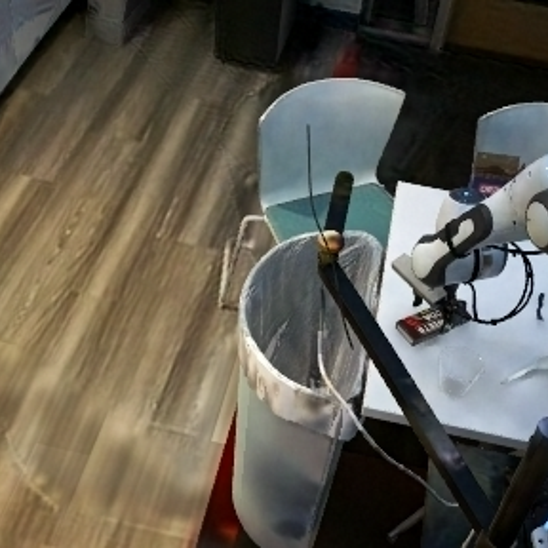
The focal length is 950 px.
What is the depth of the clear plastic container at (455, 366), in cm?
193.9
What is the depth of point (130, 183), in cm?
344.7
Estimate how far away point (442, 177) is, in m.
3.673
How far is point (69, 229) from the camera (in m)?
3.235
